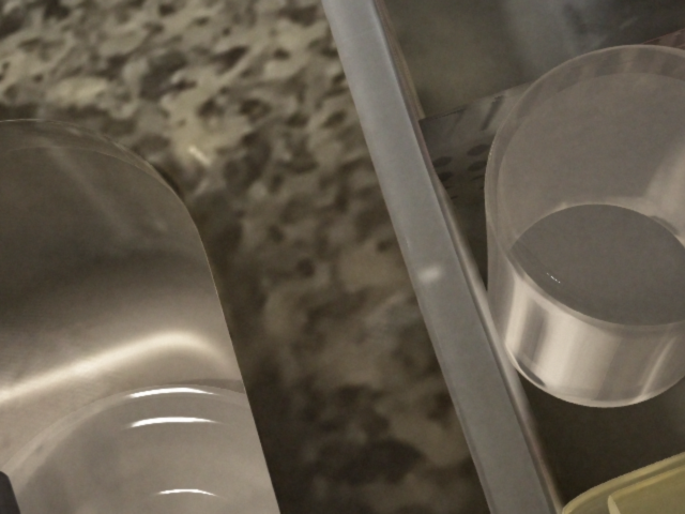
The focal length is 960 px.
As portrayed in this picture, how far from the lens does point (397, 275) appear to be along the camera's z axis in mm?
301

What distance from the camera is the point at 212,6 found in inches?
13.58

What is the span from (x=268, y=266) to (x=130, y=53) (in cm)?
9.9

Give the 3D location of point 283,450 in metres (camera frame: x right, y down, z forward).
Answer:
(-0.018, 0.058, 0.289)

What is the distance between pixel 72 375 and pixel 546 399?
0.309m

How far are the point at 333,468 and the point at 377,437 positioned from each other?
0.016 meters

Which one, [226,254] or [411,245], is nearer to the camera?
[411,245]

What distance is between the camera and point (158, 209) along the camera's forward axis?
397 mm

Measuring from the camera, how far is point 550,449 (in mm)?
270

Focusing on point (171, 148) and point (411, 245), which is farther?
point (171, 148)

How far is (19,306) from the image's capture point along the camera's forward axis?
47.6cm

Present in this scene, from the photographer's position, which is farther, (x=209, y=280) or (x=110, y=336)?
(x=110, y=336)

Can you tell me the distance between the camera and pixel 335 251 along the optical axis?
307 millimetres

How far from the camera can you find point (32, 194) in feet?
1.298

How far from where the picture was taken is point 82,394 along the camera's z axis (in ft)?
1.655

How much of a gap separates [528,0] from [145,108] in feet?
0.445

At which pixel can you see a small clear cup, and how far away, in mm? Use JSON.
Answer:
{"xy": [574, 164], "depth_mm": 194}

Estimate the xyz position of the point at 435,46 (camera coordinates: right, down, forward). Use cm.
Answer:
(3.1, -7.0, 31.7)
